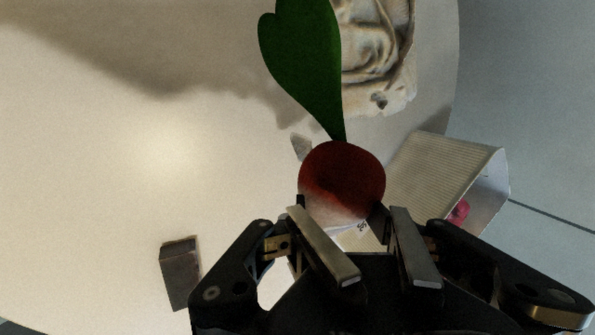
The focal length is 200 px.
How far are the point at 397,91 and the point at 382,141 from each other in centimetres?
17.2

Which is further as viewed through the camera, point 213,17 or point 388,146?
point 388,146

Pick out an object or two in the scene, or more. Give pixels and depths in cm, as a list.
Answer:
- plush radish (324, 180): 14.4 cm

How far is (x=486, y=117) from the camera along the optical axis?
652 mm

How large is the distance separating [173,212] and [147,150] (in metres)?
0.101

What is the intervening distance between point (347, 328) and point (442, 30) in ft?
1.841

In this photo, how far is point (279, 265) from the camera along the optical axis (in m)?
0.452

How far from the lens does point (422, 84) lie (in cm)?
44.1

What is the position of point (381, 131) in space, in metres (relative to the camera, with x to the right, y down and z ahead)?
(0.189, -0.080, 0.438)

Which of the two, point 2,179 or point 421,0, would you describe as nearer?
point 2,179

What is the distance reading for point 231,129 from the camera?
288 mm

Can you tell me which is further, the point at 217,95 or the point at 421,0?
the point at 421,0

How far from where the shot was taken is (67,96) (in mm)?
201

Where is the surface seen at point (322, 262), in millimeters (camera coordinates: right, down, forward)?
(10, 38, 78)

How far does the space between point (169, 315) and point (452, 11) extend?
32.04 inches

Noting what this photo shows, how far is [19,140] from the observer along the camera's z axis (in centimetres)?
19.7

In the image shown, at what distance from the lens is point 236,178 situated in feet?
1.053

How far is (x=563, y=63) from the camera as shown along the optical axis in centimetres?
47.9
